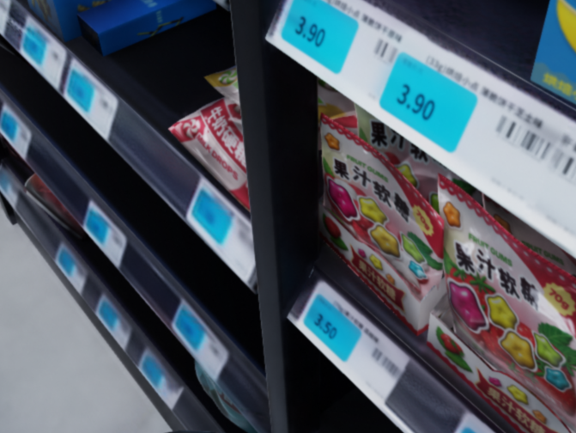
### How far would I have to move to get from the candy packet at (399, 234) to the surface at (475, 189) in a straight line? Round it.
0.05 m

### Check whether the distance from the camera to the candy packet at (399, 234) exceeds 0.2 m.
yes

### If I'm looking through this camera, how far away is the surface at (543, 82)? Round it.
0.28 m

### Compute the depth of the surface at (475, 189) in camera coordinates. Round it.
0.44 m

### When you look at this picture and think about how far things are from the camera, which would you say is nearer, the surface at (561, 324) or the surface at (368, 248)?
the surface at (561, 324)

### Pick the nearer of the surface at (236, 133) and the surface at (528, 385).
the surface at (528, 385)

